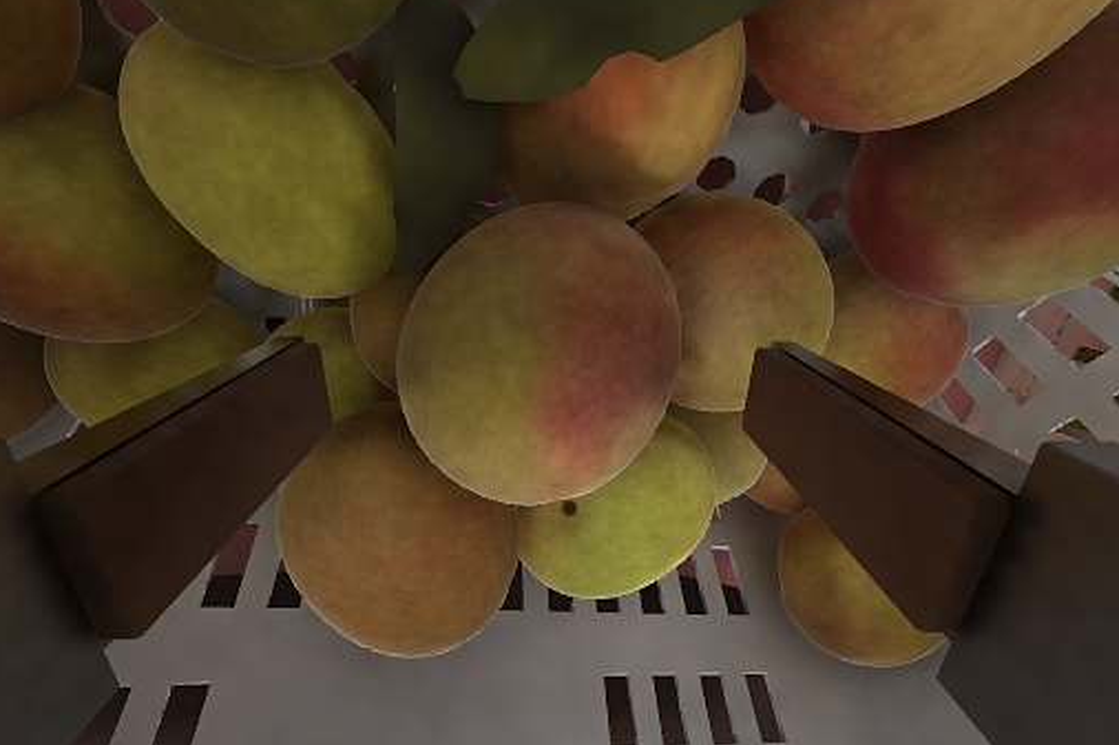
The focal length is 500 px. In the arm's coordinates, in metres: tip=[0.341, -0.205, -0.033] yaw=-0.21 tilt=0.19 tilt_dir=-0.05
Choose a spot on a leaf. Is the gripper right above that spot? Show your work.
Leaf: pixel (438, 107)
Going straight down, the gripper lands at: (507, 331)
Offset right in the picture: about -0.014 m
Offset up in the picture: about 0.045 m
Picture right, in the arm's axes = (cos(yaw), sin(yaw)) = (cos(-0.21), sin(-0.21)) = (0.978, -0.208)
Picture up, in the arm's axes = (-sin(yaw), cos(yaw)) = (0.208, 0.978)
Move = offset right * picture right + offset up * picture up = -0.014 * (0.978, -0.208) + 0.045 * (0.208, 0.978) = (-0.004, 0.047) m
New position = tip + move = (0.341, -0.205) + (-0.004, 0.047) = (0.337, -0.158) m
Length of the move = sqrt((-0.004)^2 + 0.047^2) = 0.047 m
Lined up (within 0.02 m)? 0.047 >= 0.02, so no
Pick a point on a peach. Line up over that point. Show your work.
Peach: pixel (239, 182)
Going straight down, the gripper lands at: (507, 331)
Offset right in the picture: about -0.047 m
Offset up in the picture: about 0.032 m
Picture right, in the arm's axes = (cos(yaw), sin(yaw)) = (cos(-0.21), sin(-0.21)) = (0.978, -0.208)
Picture up, in the arm's axes = (-sin(yaw), cos(yaw)) = (0.208, 0.978)
Move = offset right * picture right + offset up * picture up = -0.047 * (0.978, -0.208) + 0.032 * (0.208, 0.978) = (-0.039, 0.041) m
New position = tip + move = (0.341, -0.205) + (-0.039, 0.041) = (0.302, -0.164) m
Length of the move = sqrt((-0.039)^2 + 0.041^2) = 0.057 m
Lined up to begin with (within 0.02 m)? 0.057 >= 0.02, so no
